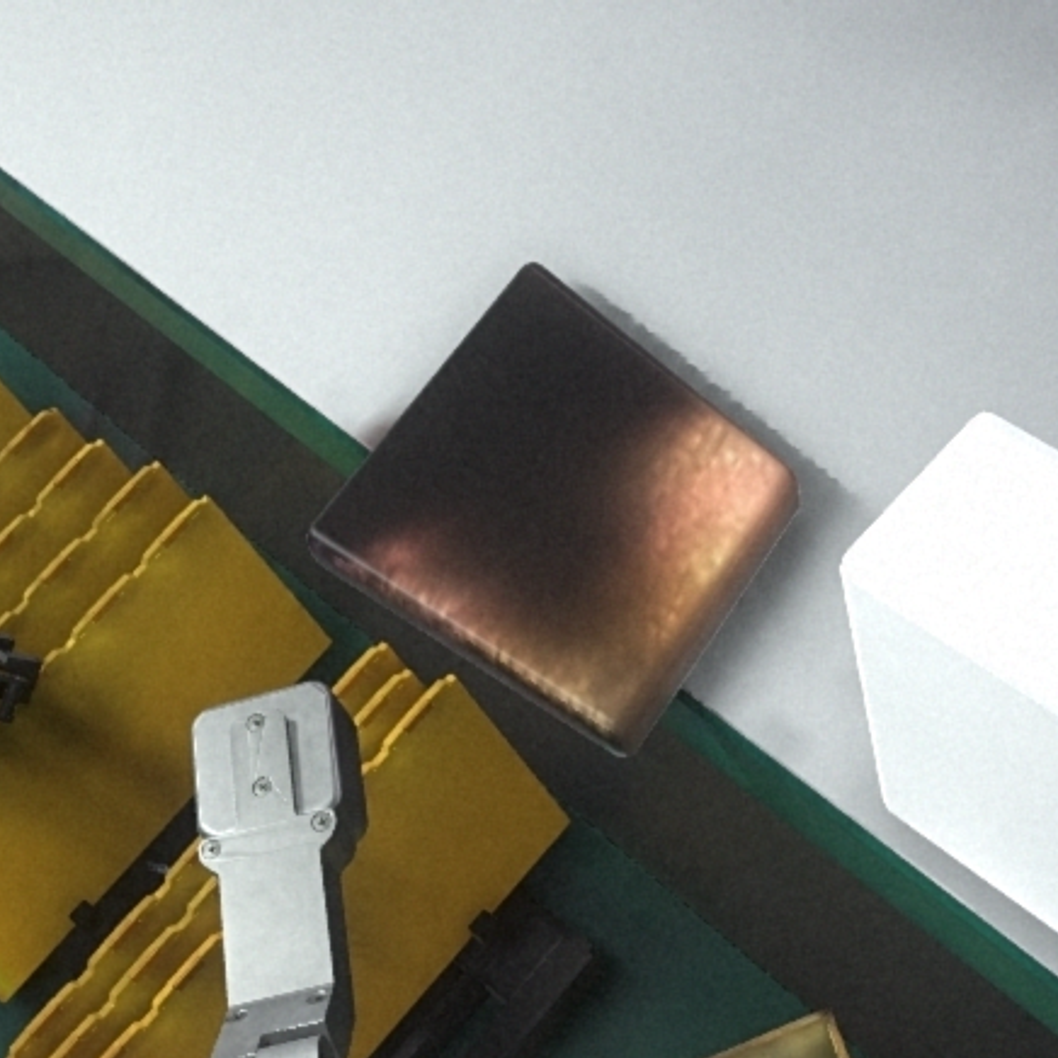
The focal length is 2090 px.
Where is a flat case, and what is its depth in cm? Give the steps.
Position in the image: (530, 569)
Edges: (460, 655), (684, 379)
Size in pixels = √((684 − 460)² + (655 − 379)²) = 355 px
Actual size ≈ 7.6 cm
Distance from the camera = focal length × actual size / size in pixels = 2090 × 7.6 / 355 = 44.7 cm
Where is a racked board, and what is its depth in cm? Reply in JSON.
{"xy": [103, 770], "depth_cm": 90.9}
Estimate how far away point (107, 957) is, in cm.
79.9
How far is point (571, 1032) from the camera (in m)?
0.86
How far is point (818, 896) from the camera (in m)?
0.86
